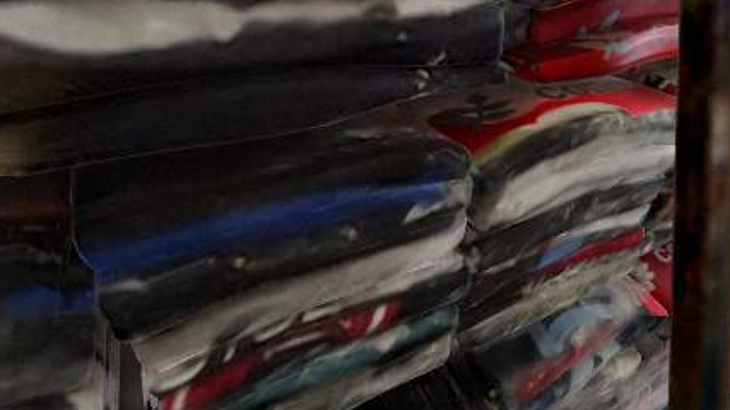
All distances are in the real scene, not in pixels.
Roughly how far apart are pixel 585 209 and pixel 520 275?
9.1 cm

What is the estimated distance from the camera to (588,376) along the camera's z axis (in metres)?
0.638

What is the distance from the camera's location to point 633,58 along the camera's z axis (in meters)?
0.312

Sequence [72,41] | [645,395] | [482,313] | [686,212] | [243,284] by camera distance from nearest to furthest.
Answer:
[72,41] < [686,212] < [243,284] < [482,313] < [645,395]

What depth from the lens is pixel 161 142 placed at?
19.5cm

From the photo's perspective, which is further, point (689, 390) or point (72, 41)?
point (689, 390)

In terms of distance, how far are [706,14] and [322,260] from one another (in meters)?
0.231

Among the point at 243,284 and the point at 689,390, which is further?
the point at 243,284

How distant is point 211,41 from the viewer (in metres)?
0.193

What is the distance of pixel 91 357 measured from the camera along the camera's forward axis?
0.263 meters

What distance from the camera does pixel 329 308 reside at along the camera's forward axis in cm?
32.2

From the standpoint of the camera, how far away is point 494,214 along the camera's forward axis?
363mm

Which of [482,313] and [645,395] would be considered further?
[645,395]

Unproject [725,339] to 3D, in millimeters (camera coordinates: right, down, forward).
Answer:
(153, 55, 196)

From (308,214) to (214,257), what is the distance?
0.059 meters

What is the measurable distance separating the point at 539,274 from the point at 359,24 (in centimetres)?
34.2

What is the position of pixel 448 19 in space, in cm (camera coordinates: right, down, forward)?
(4.7, -10.7, 24.3)

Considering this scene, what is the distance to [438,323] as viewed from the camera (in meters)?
0.390

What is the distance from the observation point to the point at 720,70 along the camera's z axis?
171mm

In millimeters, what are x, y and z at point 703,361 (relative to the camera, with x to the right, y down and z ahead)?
(146, 66, 200)

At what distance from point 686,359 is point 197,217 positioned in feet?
0.800

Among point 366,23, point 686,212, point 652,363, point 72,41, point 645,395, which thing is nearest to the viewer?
point 72,41

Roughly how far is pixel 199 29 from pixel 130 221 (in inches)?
4.11
